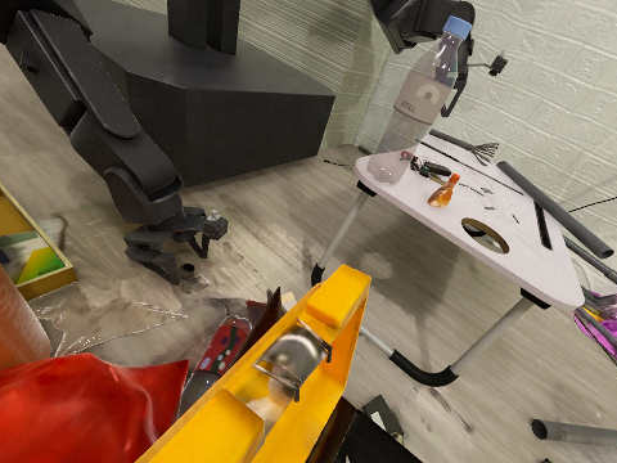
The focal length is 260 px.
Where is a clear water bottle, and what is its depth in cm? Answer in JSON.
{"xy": [387, 160], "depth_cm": 37.9}
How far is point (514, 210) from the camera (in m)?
0.547
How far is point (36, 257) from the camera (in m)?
0.367
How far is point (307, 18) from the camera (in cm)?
91.1
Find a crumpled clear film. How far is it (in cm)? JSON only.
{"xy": [70, 314], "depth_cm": 34.4}
